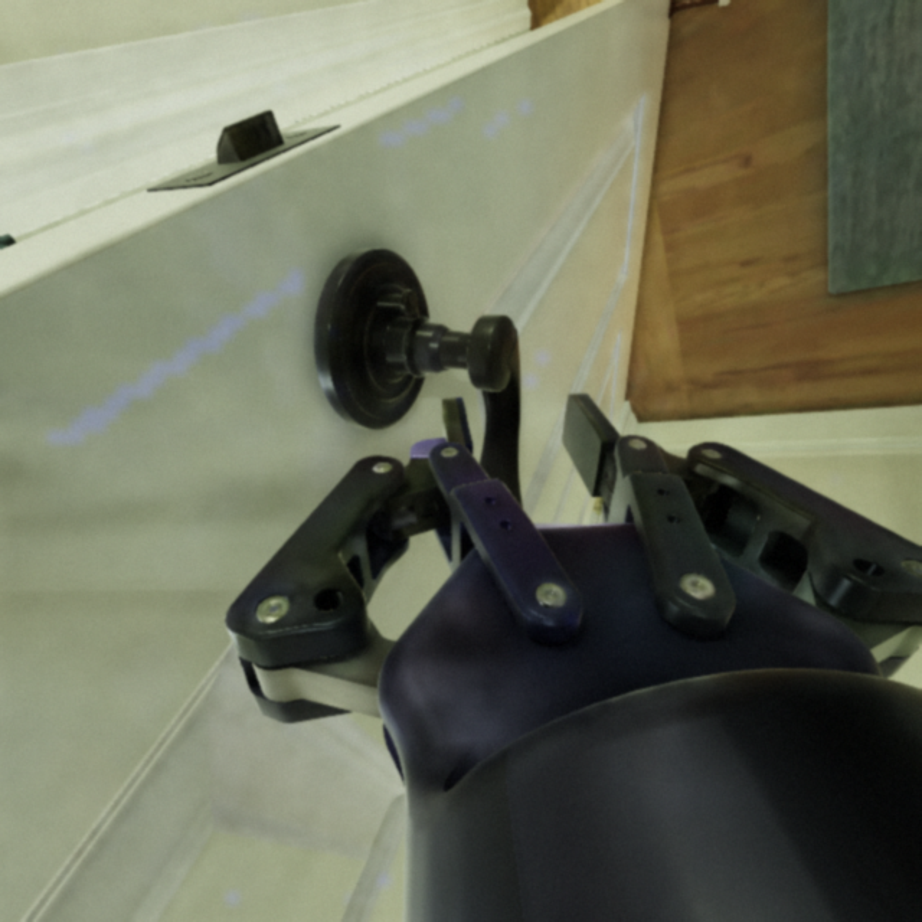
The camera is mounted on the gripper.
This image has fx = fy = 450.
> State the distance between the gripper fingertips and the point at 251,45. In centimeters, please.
39.2 cm
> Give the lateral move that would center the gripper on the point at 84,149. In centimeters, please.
left 22.9 cm
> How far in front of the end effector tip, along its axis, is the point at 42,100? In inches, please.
6.9 in
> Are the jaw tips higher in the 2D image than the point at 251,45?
no
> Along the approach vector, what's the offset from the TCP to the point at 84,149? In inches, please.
7.3 in
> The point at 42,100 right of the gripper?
no
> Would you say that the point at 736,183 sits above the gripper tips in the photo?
yes
